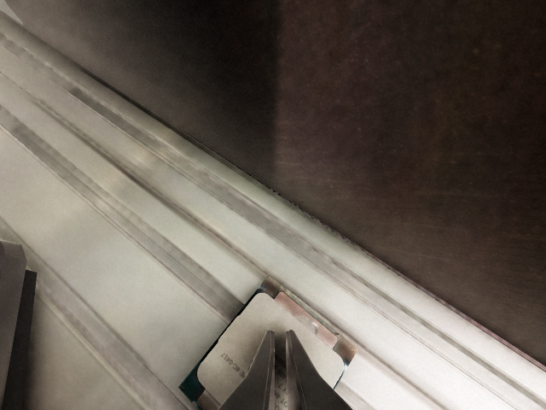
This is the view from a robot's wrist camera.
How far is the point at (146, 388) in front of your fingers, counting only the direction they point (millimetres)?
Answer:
About 12 mm along the axis.
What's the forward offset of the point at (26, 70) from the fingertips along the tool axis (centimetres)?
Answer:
Roughly 7.3 cm.
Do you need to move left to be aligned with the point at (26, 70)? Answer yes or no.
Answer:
Yes.
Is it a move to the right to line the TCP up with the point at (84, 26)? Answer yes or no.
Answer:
No.
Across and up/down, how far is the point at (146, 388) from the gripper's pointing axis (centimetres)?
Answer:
Shift 5.5 cm to the left and 2.3 cm down.
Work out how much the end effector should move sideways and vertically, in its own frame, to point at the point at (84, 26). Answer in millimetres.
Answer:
The alignment correction needed for the point at (84, 26) in the end effector's frame is 92 mm to the left and 137 mm up.
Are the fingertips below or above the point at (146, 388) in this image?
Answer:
In the image, the fingertips are above the point at (146, 388).
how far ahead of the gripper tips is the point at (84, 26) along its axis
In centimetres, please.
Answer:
2.3 cm.
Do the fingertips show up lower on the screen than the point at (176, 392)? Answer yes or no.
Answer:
No.
